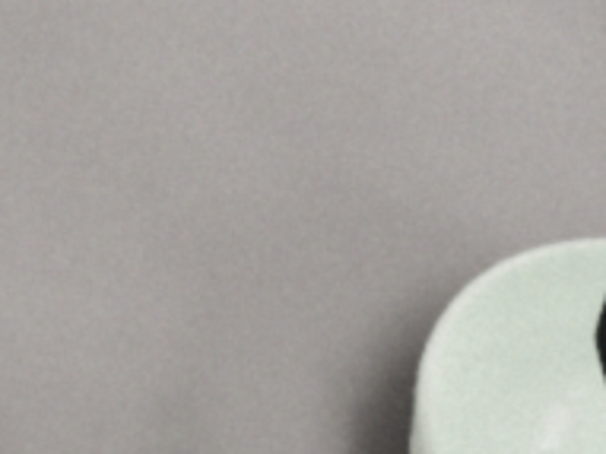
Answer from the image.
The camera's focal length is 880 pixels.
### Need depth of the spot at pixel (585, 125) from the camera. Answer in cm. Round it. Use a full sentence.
Seen from the camera, the spot at pixel (585, 125) lies at a depth of 38 cm.

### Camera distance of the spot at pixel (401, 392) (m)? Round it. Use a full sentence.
In camera coordinates, the spot at pixel (401, 392) has a depth of 0.26 m.

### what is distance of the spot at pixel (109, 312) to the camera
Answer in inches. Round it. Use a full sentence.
In camera coordinates, the spot at pixel (109, 312) has a depth of 10 in.

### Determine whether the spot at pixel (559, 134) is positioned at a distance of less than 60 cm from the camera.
Yes

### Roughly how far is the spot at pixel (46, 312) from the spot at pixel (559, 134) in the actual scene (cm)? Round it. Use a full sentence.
The distance separating the spot at pixel (46, 312) and the spot at pixel (559, 134) is roughly 22 cm.

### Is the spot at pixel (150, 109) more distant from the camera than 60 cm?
No

